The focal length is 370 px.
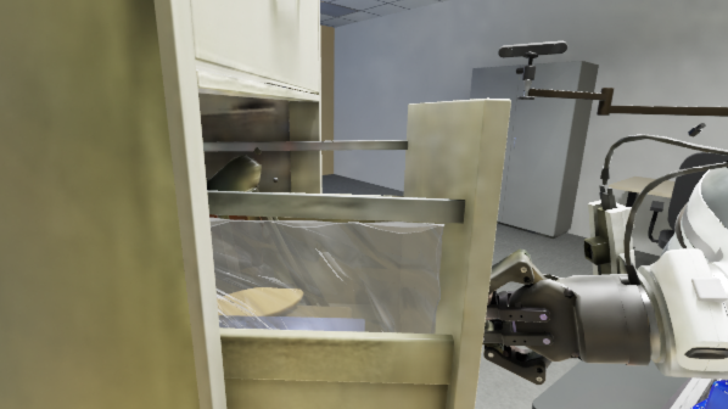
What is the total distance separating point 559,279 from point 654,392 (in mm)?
747

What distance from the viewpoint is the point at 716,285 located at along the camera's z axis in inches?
8.90

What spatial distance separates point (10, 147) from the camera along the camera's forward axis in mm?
146

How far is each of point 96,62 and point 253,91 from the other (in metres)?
0.09

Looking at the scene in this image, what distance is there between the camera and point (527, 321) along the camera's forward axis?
33.3cm

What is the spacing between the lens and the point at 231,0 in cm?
18.6

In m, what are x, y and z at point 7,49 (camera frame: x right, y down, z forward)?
(-0.131, -0.057, 0.136)

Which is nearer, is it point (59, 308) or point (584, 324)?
point (59, 308)

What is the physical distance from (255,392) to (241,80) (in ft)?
0.58

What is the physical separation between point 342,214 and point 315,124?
34.2 centimetres

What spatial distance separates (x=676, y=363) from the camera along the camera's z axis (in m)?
0.27

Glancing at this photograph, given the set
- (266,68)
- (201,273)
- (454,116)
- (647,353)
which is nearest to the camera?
(201,273)

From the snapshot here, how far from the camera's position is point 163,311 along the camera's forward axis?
0.16 meters

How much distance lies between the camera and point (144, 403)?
176 millimetres

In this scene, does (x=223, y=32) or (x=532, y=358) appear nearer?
(x=223, y=32)

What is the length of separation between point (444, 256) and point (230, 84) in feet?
0.51

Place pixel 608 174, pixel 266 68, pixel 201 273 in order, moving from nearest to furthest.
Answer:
1. pixel 201 273
2. pixel 266 68
3. pixel 608 174

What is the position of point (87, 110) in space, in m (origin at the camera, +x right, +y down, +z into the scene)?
(-0.106, -0.036, 0.141)

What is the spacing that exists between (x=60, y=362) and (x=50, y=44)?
0.14 meters

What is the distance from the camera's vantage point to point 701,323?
0.23 m

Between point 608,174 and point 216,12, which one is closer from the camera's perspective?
point 216,12

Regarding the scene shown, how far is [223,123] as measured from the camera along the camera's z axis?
1.688 ft

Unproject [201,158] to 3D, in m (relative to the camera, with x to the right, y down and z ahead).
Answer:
(-0.069, -0.020, 0.157)
